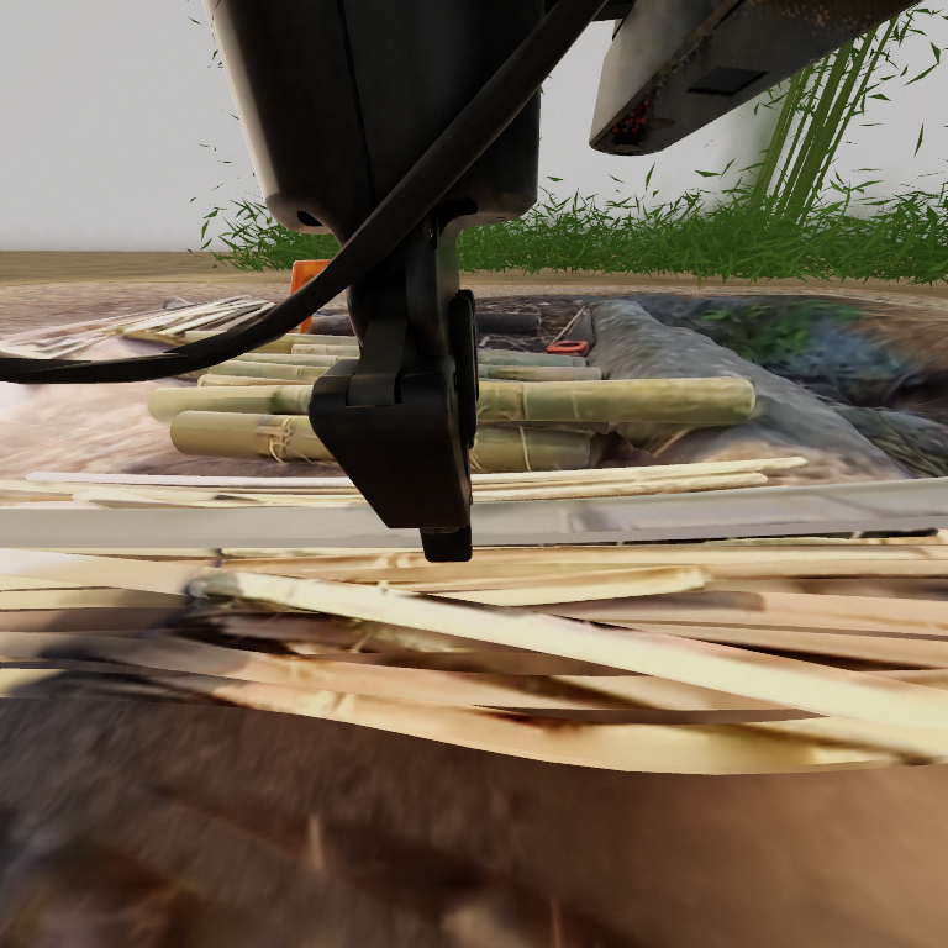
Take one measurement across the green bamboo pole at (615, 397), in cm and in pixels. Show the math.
Real span ≈ 6.3 cm
Edge pixels: (615, 380), (615, 421)
Span in pixels = 421 - 380 = 41 px
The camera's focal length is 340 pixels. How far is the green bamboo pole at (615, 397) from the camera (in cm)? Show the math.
Depth = focal length × real span / span in pixels = 340 × 6.3 / 41 = 52.2 cm
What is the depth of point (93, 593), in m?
0.288
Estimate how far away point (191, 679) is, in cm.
24.7
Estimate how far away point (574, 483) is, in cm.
42.4
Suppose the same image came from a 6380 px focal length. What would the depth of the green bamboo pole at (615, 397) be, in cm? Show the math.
Depth = focal length × real span / span in pixels = 6380 × 6.3 / 41 = 980.3 cm
